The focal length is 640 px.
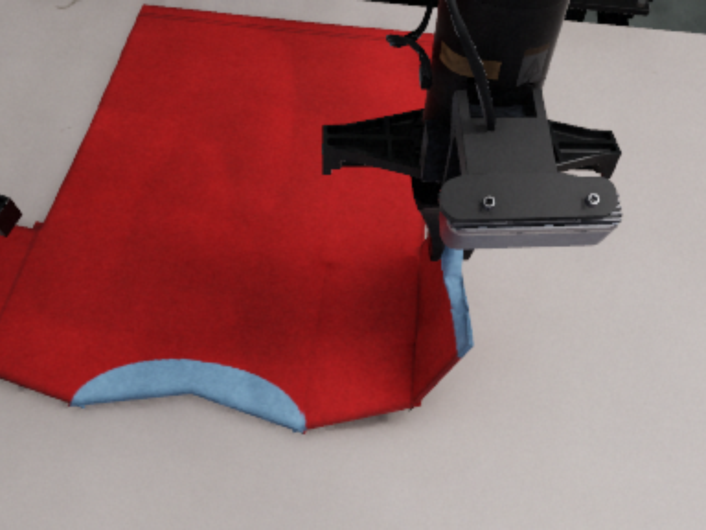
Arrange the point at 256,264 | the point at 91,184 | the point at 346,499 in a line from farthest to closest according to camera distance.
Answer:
1. the point at 91,184
2. the point at 256,264
3. the point at 346,499

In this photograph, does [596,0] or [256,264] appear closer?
[256,264]

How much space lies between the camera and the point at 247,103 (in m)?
0.601

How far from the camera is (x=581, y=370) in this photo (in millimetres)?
472

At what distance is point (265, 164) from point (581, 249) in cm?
27.9

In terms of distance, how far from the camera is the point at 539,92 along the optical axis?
11.60 inches

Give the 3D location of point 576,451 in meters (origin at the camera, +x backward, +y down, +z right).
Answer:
(-0.441, 0.130, 0.155)

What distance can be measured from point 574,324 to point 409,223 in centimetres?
15.2

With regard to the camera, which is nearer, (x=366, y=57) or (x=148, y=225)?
(x=148, y=225)

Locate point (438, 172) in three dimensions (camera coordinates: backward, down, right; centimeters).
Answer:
(-32.7, -4.7, 4.4)

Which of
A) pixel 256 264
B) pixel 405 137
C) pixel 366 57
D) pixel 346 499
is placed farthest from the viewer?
pixel 366 57

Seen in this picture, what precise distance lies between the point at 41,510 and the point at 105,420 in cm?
6.5

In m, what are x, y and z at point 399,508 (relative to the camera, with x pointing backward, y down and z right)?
(-0.421, 0.160, 0.031)

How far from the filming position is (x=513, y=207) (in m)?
0.271

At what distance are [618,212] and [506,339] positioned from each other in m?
0.224

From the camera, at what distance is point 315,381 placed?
45.9 cm

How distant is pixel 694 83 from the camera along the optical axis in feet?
2.073

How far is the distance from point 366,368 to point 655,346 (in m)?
0.223

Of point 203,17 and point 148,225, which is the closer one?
point 148,225

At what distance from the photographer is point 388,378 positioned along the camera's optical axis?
44.8 cm

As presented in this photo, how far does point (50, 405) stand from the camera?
456 mm

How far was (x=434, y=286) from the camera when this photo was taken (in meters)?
0.441

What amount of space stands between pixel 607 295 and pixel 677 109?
0.235 metres
